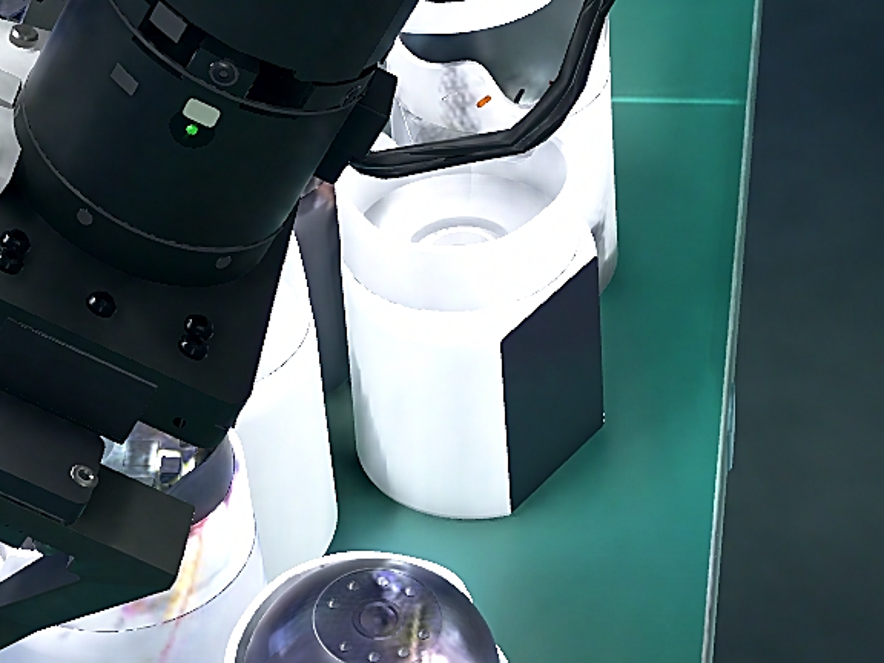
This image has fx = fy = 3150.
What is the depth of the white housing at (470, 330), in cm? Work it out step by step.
Physical size ≈ 9.1 cm
Edges: (348, 341), (599, 320)
Apparent size = √((599 - 348)² + (341 - 320)²) = 252 px
Depth = focal length · physical size / apparent size = 3150 · 9.1 / 252 = 113.8 cm
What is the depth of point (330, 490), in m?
1.117
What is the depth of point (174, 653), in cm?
97.4
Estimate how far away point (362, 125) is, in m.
0.594
